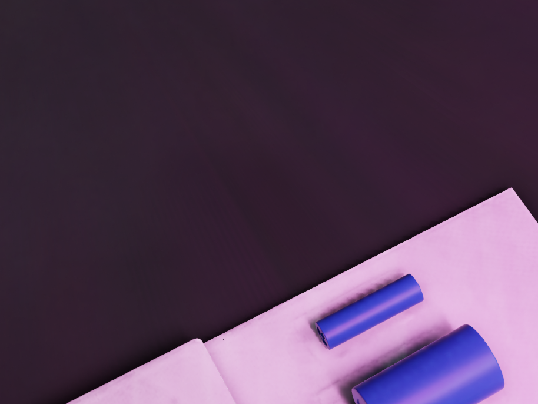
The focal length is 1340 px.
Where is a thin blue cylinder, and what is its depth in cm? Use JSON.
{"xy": [361, 321], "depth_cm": 60.4}
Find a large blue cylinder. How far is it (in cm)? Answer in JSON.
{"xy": [467, 368], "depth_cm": 56.7}
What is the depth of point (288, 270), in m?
0.64
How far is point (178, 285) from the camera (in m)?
0.65
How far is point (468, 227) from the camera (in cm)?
63.6
